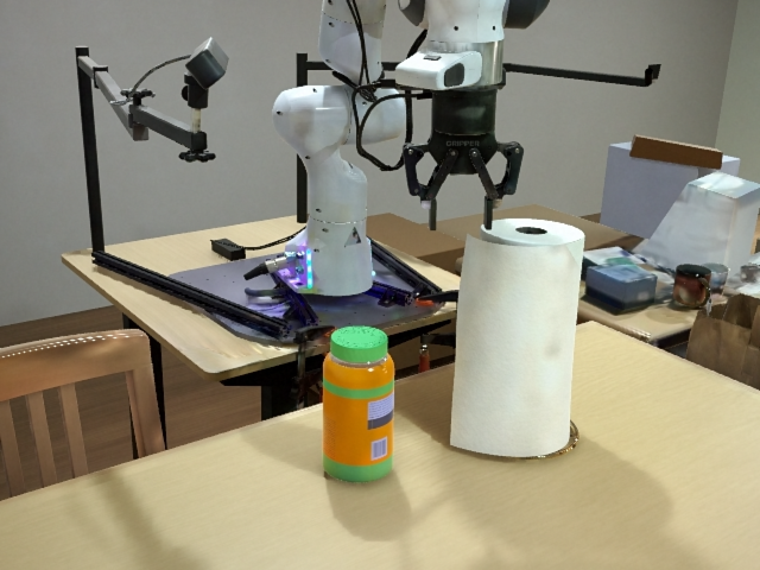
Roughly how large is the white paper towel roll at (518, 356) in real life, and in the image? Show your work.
Actual span ~ 31.9 cm
Edge pixels: (513, 458), (525, 218)
Apparent span = sqrt((525 - 513)**2 + (458 - 218)**2) = 240 px
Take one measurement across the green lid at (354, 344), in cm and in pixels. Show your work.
Actual span ~ 6.9 cm
Edge pixels: (330, 344), (386, 344)
Apparent span = 386 - 330 = 56 px
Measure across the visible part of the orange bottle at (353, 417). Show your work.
Actual span ~ 8.7 cm
Edge pixels: (323, 417), (392, 418)
Apparent span = sqrt((392 - 323)**2 + (418 - 417)**2) = 69 px
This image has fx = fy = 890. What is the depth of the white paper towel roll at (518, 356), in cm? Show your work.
Distance from the camera = focal length * actual span / apparent span = 890 * 31.9 / 240 = 118.3 cm
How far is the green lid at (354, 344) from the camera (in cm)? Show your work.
Distance from the camera = focal length * actual span / apparent span = 890 * 6.9 / 56 = 109.7 cm
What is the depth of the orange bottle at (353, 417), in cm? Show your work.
Distance from the camera = focal length * actual span / apparent span = 890 * 8.7 / 69 = 112.2 cm
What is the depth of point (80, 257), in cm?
203.8
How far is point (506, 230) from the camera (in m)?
1.170
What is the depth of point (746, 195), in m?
2.763
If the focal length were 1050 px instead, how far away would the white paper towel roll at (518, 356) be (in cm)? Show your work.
Distance from the camera = focal length * actual span / apparent span = 1050 * 31.9 / 240 = 139.6 cm
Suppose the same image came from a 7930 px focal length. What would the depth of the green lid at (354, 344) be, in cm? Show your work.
Distance from the camera = focal length * actual span / apparent span = 7930 * 6.9 / 56 = 977.1 cm
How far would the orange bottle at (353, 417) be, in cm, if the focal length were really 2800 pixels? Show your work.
Distance from the camera = focal length * actual span / apparent span = 2800 * 8.7 / 69 = 353.0 cm
